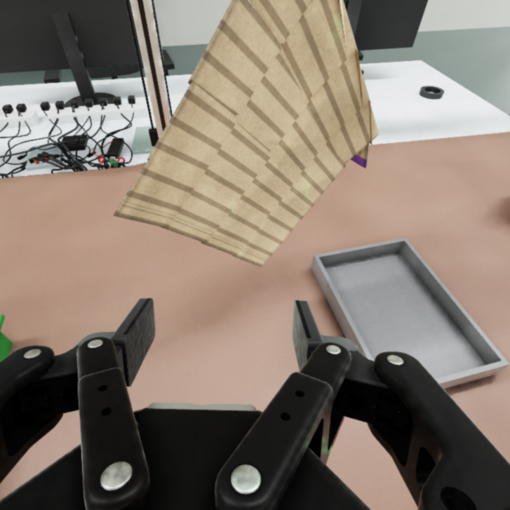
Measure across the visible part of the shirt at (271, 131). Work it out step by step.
True size ~ 30.6 cm
Opposite edges: (210, 246), (343, 0)
Size in the image = sqrt((343 - 210)**2 + (246 - 0)**2) = 280 px
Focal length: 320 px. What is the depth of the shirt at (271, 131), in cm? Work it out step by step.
Distance from the camera = focal length * true size / size in the image = 320 * 30.6 / 280 = 35.0 cm
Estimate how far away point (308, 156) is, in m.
0.44
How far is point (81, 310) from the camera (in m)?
0.62
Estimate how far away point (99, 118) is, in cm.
116.2
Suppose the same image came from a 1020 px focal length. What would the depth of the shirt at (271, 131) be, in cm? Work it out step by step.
Distance from the camera = focal length * true size / size in the image = 1020 * 30.6 / 280 = 111.5 cm
